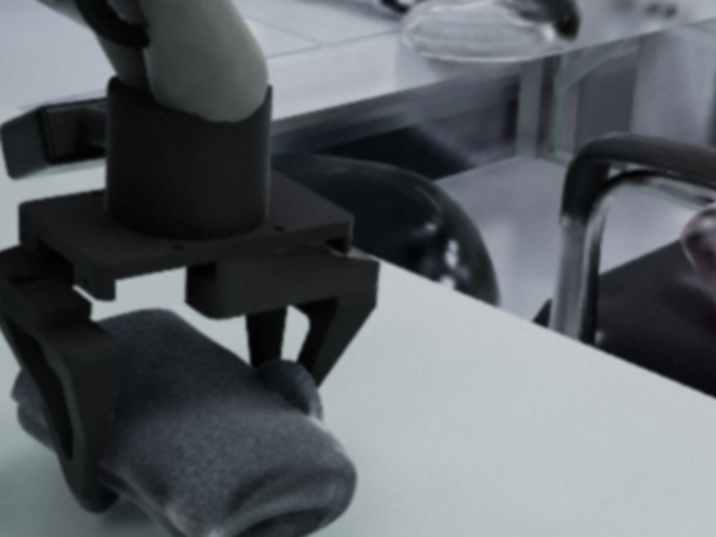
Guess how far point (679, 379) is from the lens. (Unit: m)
It's roughly 1.65 meters from the lens.
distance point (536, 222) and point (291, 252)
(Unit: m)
Best guess: 2.03 meters.
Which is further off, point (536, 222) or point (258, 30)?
Point (536, 222).
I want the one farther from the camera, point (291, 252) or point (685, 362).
The more distant is point (685, 362).
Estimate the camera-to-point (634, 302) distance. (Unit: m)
Estimated at 1.78 meters.
